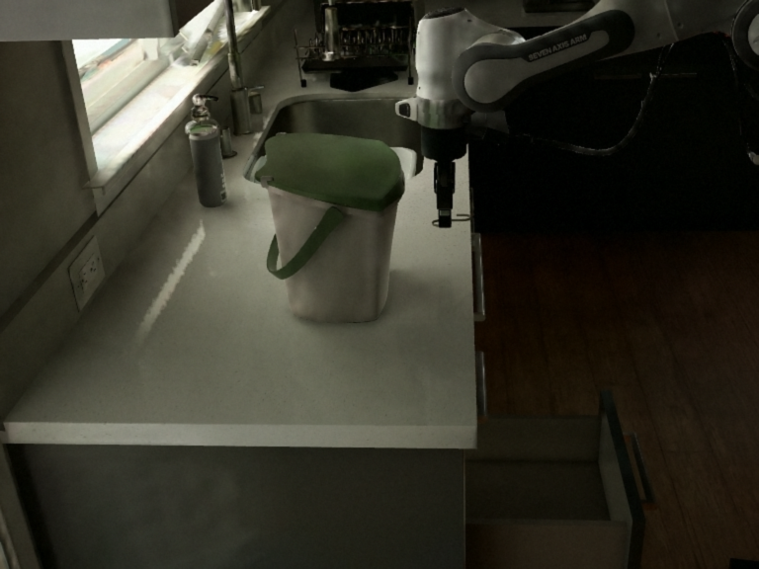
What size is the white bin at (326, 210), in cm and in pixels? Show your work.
True size ≈ 30.5 cm
Edges: (312, 320), (335, 135)
Size in the image = sqrt((335 - 312)^2 + (320 - 135)^2) = 186 px
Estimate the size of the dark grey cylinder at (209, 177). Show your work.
True size ≈ 16.2 cm
Edges: (202, 125), (214, 207)
Size in the image = sqrt((214 - 202)^2 + (207 - 125)^2) = 83 px
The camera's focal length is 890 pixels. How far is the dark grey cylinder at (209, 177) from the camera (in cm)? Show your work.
Depth = focal length * true size / size in the image = 890 * 16.2 / 83 = 173.7 cm
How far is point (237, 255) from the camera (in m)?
1.598
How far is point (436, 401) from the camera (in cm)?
117.9
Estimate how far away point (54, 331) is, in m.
1.335
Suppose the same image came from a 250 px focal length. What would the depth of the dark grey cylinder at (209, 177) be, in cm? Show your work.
Depth = focal length * true size / size in the image = 250 * 16.2 / 83 = 48.8 cm
